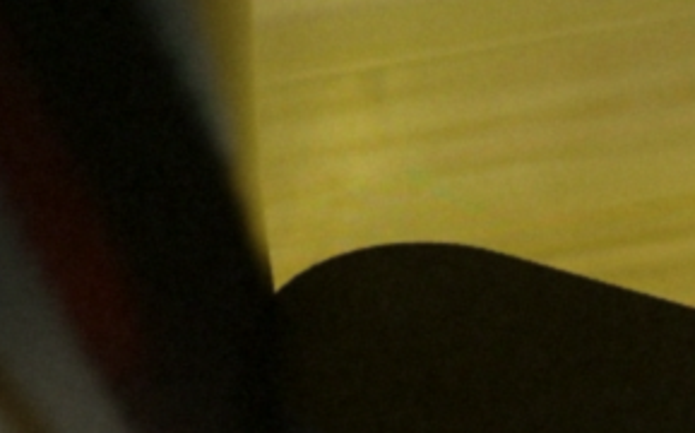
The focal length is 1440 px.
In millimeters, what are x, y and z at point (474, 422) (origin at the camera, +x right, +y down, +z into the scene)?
(8, 14, 95)

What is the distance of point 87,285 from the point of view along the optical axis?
0.071m

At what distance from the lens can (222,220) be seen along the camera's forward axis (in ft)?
0.266

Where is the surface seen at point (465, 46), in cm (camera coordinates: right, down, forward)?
(2.3, -3.4, 29.2)

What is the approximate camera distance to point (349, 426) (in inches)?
3.70

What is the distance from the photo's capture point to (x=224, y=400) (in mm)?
97

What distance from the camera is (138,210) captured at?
0.229 ft

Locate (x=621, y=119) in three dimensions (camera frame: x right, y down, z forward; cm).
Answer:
(5.9, -2.1, 31.6)

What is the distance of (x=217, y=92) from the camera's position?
0.072 m

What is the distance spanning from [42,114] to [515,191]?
0.279 metres

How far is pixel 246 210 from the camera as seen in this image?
0.086m

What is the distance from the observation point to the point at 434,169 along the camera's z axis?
12.68 inches

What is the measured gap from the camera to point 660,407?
0.096 meters
